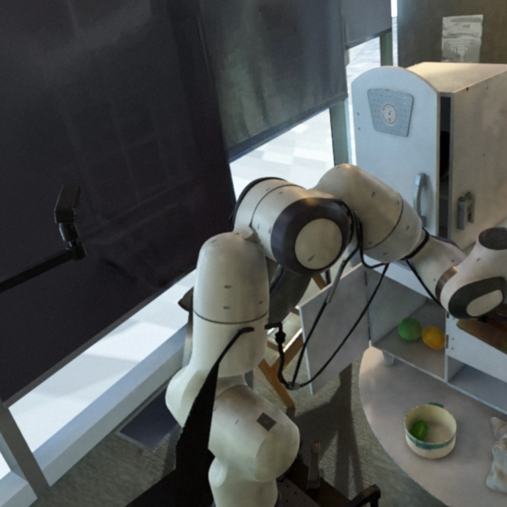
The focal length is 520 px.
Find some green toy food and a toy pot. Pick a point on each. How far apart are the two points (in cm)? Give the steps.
Green toy food: pixel (405, 329), depth: about 150.7 cm
Toy pot: pixel (438, 432), depth: about 131.9 cm
Difference across the image: about 24.2 cm
Depth difference = 150.7 - 131.9 = 18.8 cm
Total distance = sqrt(difference across the image^2 + depth difference^2) = sqrt(24.2^2 + 18.8^2) = 30.6 cm
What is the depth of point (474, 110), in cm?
108.2
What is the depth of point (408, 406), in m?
1.410
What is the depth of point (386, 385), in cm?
149.3
